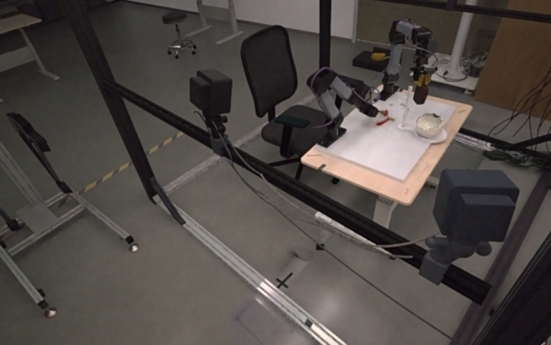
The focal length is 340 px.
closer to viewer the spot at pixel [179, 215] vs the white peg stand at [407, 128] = the white peg stand at [407, 128]
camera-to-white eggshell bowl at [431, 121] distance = 1.9 m
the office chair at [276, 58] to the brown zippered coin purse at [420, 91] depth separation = 0.6 m
